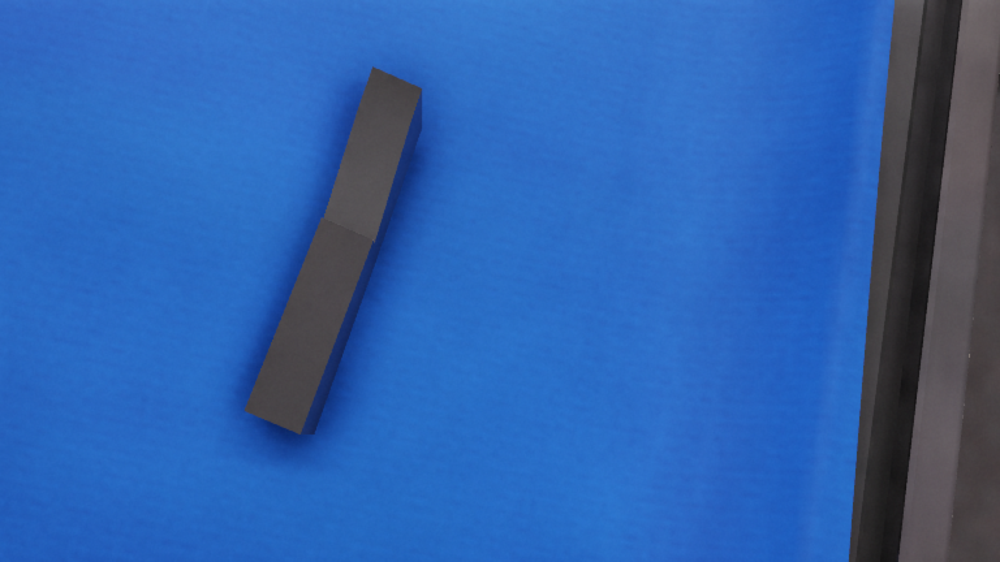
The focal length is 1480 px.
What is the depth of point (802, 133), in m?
0.226
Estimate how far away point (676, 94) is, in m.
0.237
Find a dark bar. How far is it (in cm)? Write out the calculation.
Position in the image: (347, 242)
Edges: (278, 425), (406, 82)
Apparent size = sqrt((406 - 278)^2 + (425 - 82)^2) = 366 px
Real size ≈ 5.5 cm
Depth = focal length * real size / apparent size = 1480 * 5.5 / 366 = 22.2 cm
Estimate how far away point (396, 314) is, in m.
0.223
